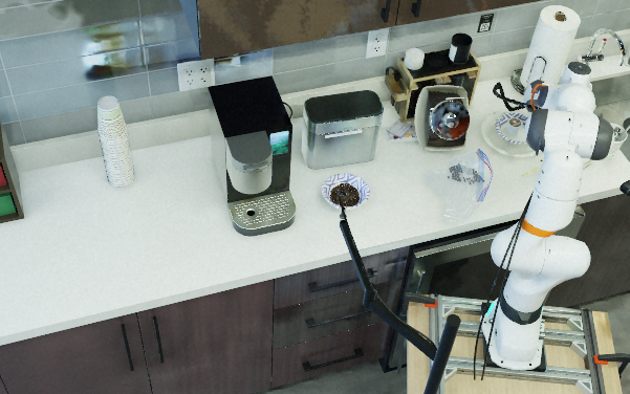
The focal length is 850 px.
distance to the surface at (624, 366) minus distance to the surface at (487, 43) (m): -0.54
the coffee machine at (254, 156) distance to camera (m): 2.37
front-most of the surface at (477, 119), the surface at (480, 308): surface at (480, 308)
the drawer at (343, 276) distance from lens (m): 2.69
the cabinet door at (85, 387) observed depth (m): 2.70
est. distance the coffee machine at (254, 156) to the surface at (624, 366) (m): 1.22
